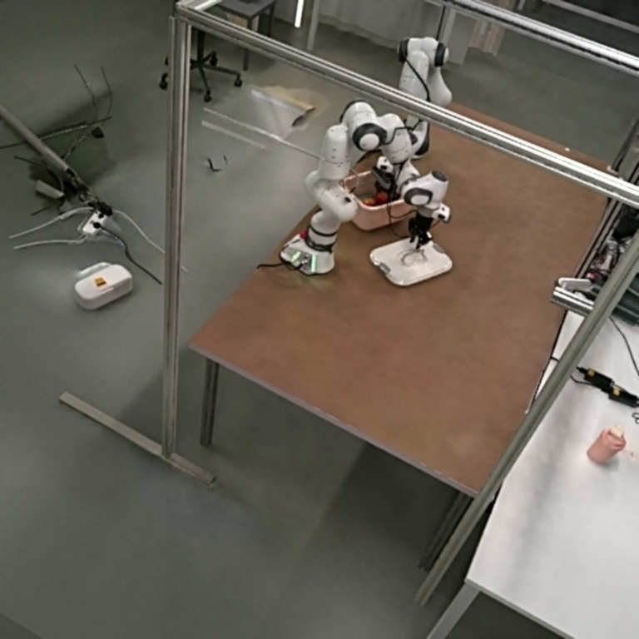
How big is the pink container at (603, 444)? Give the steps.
True span ≈ 15.6 cm
Edge pixels: (592, 459), (624, 428)
Span in pixels = √((624 - 592)² + (459 - 428)²) = 45 px
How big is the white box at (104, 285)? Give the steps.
True span ≈ 29.3 cm
Edge pixels: (76, 300), (130, 273)
Span in pixels = √((130 - 76)² + (300 - 273)²) = 60 px
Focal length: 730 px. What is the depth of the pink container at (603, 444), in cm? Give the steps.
Depth = focal length · true span / span in pixels = 730 · 15.6 / 45 = 253.1 cm
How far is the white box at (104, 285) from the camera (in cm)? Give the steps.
Depth = focal length · true span / span in pixels = 730 · 29.3 / 60 = 356.5 cm
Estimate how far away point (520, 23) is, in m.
2.013
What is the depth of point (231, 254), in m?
4.074
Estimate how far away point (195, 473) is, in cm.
306.4
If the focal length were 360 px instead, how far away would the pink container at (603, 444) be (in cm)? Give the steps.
Depth = focal length · true span / span in pixels = 360 · 15.6 / 45 = 124.8 cm
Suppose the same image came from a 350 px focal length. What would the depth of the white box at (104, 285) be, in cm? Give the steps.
Depth = focal length · true span / span in pixels = 350 · 29.3 / 60 = 170.9 cm
